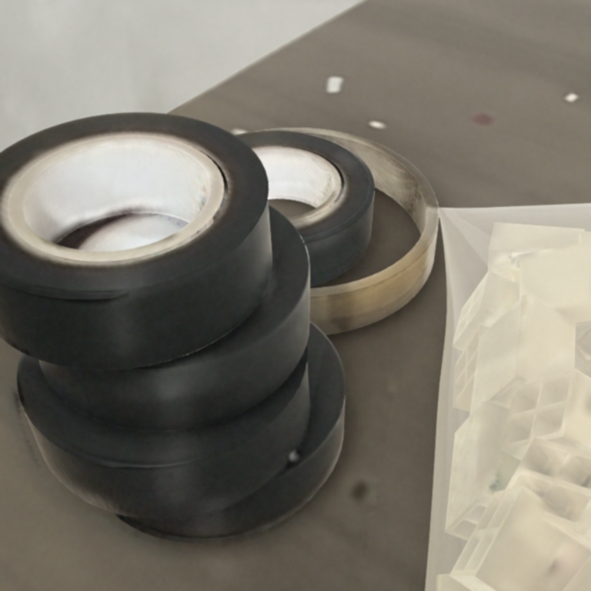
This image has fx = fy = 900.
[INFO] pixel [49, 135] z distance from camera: 8 inches
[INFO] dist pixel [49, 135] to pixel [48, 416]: 2 inches
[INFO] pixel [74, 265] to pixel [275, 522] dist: 3 inches
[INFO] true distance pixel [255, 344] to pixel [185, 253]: 1 inch
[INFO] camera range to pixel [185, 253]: 6 inches
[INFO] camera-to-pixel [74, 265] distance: 6 inches
